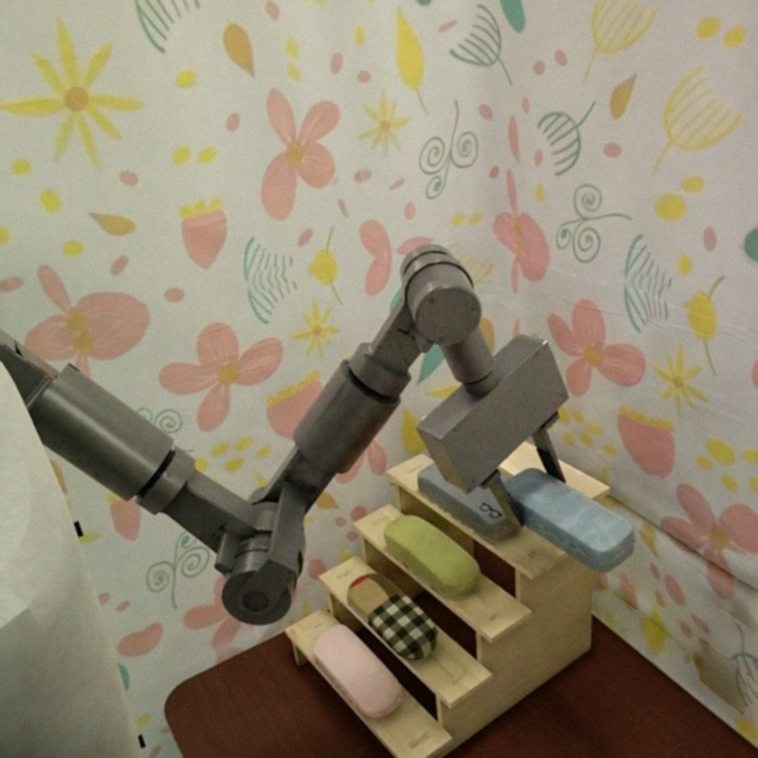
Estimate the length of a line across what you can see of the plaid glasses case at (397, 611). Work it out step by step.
Real size ≈ 6.2 cm
Opposite edges: (376, 633), (409, 599)
Apparent size = √((409 - 376)² + (633 - 599)²) = 47 px
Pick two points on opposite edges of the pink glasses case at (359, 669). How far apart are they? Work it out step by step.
Real size ≈ 6.0 cm
Opposite edges: (340, 687), (375, 655)
Apparent size = √((375 - 340)² + (687 - 655)²) = 47 px
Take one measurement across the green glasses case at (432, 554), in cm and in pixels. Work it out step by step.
Real size ≈ 6.4 cm
Opposite edges: (417, 573), (447, 536)
Apparent size = √((447 - 417)² + (573 - 536)²) = 48 px
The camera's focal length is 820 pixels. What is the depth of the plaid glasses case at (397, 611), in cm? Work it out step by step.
Distance from the camera = focal length · real size / apparent size = 820 · 6.2 / 47 = 108.2 cm
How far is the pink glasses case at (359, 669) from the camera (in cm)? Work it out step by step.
Distance from the camera = focal length · real size / apparent size = 820 · 6.0 / 47 = 104.7 cm
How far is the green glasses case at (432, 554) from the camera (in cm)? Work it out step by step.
Distance from the camera = focal length · real size / apparent size = 820 · 6.4 / 48 = 109.3 cm
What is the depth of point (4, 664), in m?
0.267
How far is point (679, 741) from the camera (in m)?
1.030
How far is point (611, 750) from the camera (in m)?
1.028
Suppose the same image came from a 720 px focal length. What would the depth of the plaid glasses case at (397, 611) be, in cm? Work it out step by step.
Distance from the camera = focal length · real size / apparent size = 720 · 6.2 / 47 = 95.0 cm
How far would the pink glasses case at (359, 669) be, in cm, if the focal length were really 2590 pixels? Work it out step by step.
Distance from the camera = focal length · real size / apparent size = 2590 · 6.0 / 47 = 330.6 cm
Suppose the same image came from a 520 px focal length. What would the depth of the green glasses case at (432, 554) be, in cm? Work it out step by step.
Distance from the camera = focal length · real size / apparent size = 520 · 6.4 / 48 = 69.3 cm
